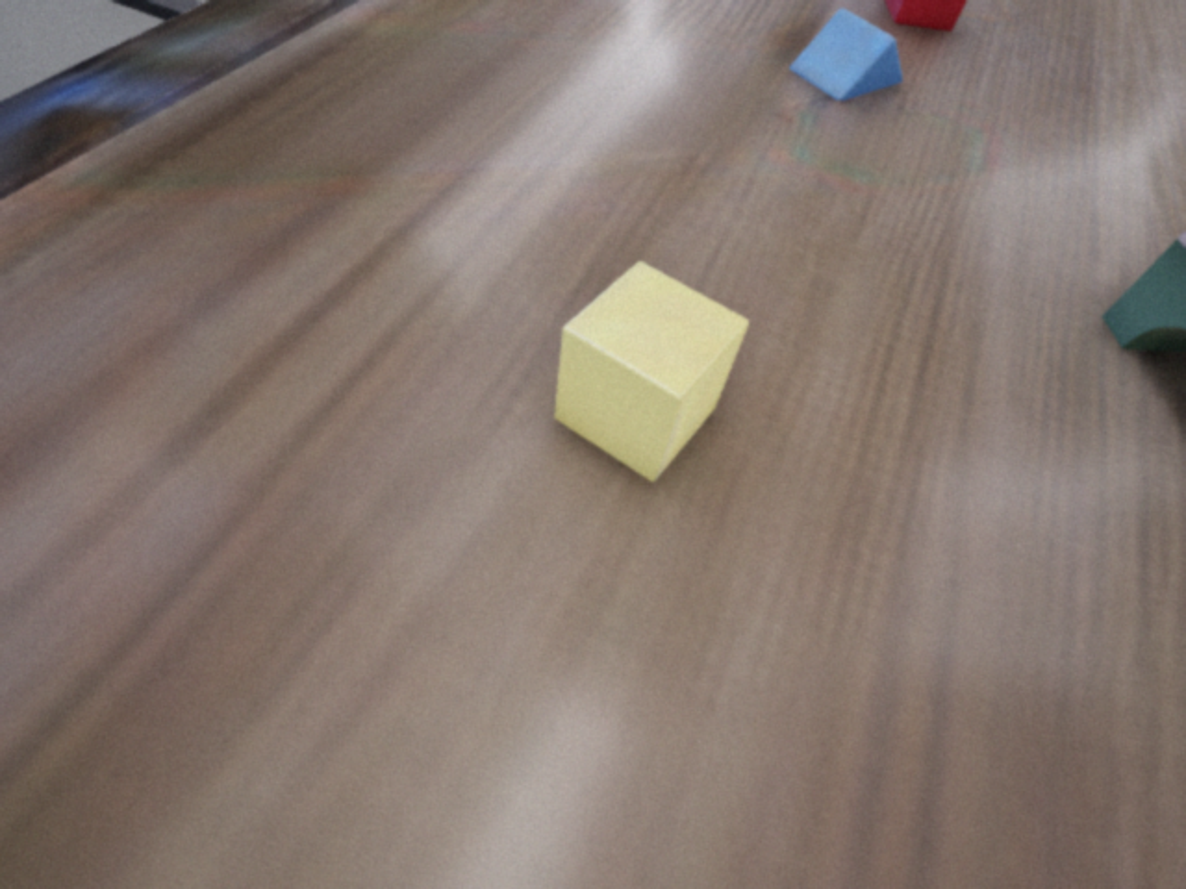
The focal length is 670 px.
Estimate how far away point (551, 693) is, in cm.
12.4
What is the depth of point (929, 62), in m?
0.301
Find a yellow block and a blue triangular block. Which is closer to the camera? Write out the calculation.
Yellow block: at (627, 343), depth ≈ 13.5 cm
Blue triangular block: at (847, 75), depth ≈ 26.7 cm
Comparison: 13.5 < 26.7
Answer: yellow block
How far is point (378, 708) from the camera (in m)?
0.119
